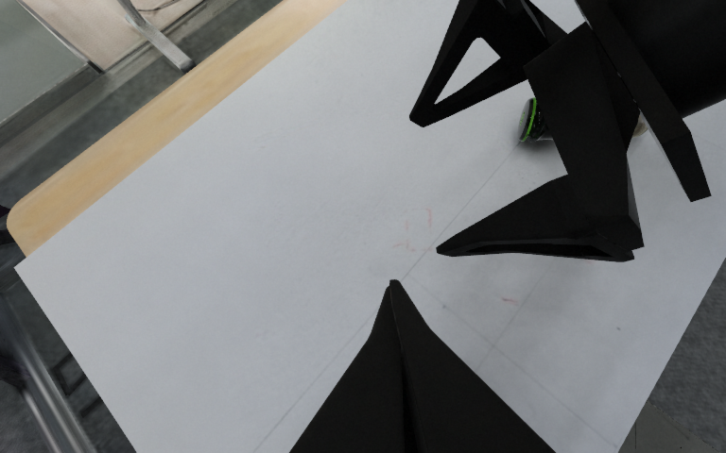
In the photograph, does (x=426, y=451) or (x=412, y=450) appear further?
(x=412, y=450)

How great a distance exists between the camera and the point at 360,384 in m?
0.059

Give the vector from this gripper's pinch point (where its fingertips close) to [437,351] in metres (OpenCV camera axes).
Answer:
(0.005, 0.001, -0.048)

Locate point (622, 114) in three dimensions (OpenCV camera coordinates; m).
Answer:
(0.078, -0.034, 0.091)

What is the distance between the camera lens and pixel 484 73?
18.5 centimetres

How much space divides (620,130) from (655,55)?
0.027 m

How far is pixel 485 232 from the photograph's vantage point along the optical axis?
0.128 metres

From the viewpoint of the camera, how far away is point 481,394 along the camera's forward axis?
0.052 m

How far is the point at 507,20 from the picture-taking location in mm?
147

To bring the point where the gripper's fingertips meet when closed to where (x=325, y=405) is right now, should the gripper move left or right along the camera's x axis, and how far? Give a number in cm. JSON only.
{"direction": "left", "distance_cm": 1.8}

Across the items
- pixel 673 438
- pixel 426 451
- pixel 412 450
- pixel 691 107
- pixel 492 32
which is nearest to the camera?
pixel 426 451

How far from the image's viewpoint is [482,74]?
7.28 inches

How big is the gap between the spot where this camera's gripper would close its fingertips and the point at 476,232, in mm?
50

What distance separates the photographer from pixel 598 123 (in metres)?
0.096

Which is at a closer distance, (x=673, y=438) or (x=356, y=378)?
(x=356, y=378)

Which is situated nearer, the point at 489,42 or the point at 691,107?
the point at 691,107

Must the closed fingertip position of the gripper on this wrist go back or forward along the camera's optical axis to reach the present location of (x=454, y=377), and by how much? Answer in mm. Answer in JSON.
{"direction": "back", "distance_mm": 56}

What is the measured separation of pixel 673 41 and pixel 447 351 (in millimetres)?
114

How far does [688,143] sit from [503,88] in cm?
11.9

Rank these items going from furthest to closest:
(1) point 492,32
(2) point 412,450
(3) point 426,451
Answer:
(1) point 492,32
(2) point 412,450
(3) point 426,451

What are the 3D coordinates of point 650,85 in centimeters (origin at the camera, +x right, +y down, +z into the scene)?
(8.1, -4.0, 8.5)

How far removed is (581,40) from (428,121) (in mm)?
104

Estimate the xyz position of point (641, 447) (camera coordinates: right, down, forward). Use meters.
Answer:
(0.563, 0.448, 0.611)

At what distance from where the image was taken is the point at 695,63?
91mm

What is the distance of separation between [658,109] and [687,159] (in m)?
0.020

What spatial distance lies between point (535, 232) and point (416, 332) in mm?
62

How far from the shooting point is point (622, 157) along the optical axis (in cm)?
9.0
